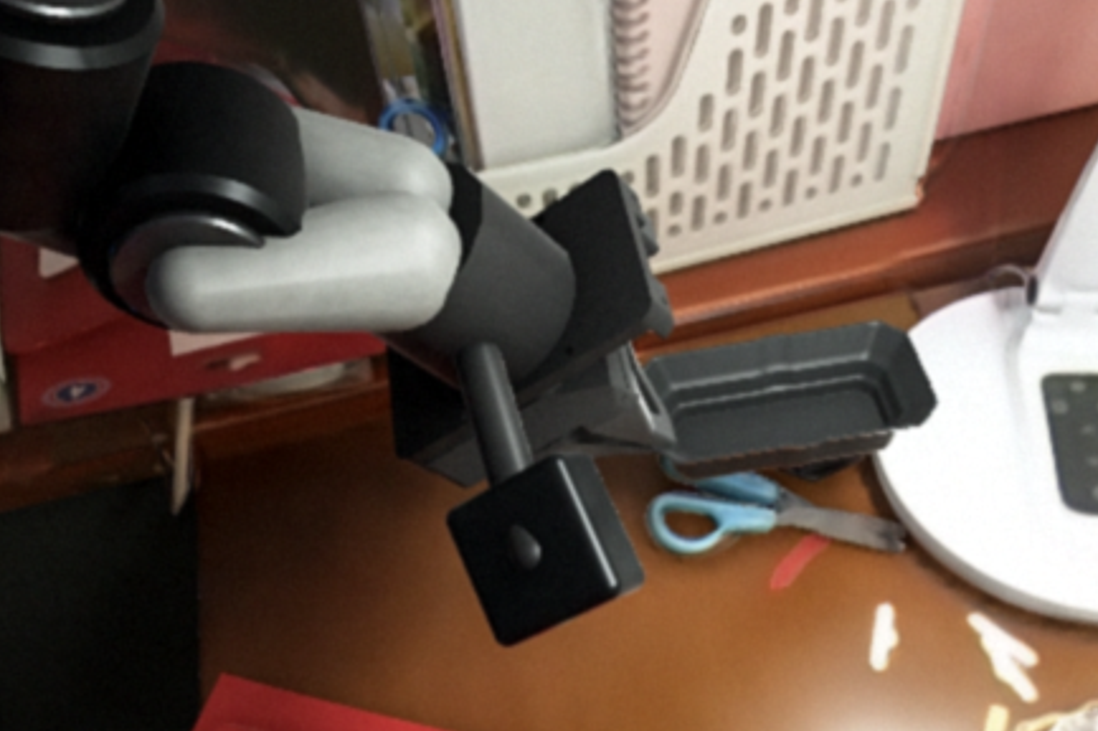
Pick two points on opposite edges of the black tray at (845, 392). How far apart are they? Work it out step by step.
True span ≈ 5.4 cm
Edge pixels: (781, 333), (799, 466)
Apparent span = √((799 - 781)² + (466 - 333)²) = 134 px
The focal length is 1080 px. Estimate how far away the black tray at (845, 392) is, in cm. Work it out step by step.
Distance = focal length · true span / apparent span = 1080 · 5.4 / 134 = 43.5 cm
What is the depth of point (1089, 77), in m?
0.58
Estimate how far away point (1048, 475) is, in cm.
44.4
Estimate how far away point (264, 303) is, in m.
0.27
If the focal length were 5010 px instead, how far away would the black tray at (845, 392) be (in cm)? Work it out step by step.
Distance = focal length · true span / apparent span = 5010 · 5.4 / 134 = 201.9 cm
